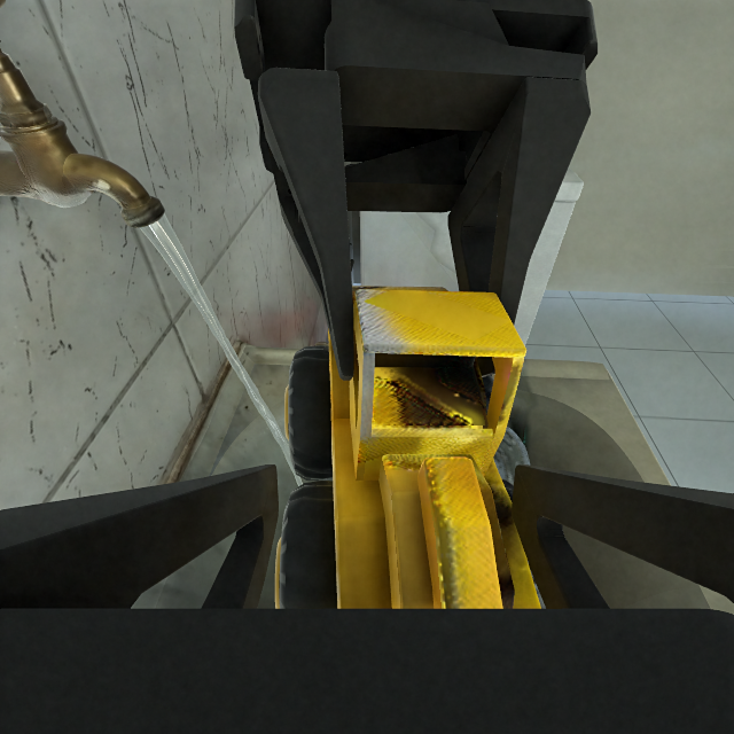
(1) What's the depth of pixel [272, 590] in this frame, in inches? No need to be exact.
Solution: around 20 inches
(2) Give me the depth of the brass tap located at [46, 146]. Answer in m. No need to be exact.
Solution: around 0.19 meters
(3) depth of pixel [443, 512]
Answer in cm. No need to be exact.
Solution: around 8 centimeters
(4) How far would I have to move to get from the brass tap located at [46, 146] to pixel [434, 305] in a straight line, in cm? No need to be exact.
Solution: around 21 centimeters
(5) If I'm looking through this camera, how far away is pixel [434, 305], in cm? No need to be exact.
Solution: around 11 centimeters
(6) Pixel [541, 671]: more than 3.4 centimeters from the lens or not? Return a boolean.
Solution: false
